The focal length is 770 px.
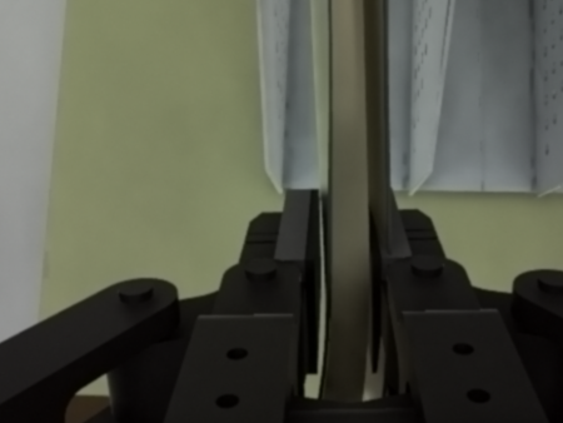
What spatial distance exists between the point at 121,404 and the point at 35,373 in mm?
22

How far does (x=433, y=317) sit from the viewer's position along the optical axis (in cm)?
9.5

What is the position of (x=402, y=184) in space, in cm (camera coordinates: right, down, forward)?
(7.7, -1.7, 48.5)

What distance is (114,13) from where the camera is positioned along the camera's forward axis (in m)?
0.519

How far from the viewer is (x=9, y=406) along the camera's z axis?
0.092 metres

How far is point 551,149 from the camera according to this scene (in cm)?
45.3

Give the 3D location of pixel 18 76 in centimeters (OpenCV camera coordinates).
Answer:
(-17.9, -9.2, 53.3)

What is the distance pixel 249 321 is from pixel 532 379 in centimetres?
4.4

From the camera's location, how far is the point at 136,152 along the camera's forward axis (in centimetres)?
50.6

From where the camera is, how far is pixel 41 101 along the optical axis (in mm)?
529

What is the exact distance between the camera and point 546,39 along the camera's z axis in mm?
468

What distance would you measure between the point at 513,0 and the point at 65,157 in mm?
311

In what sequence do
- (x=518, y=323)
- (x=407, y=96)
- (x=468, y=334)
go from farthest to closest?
(x=407, y=96) > (x=518, y=323) > (x=468, y=334)

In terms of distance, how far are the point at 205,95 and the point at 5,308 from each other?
19.1cm

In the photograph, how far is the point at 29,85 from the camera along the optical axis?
53.1 cm

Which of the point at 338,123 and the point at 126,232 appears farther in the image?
the point at 126,232

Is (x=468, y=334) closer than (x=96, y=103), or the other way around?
(x=468, y=334)
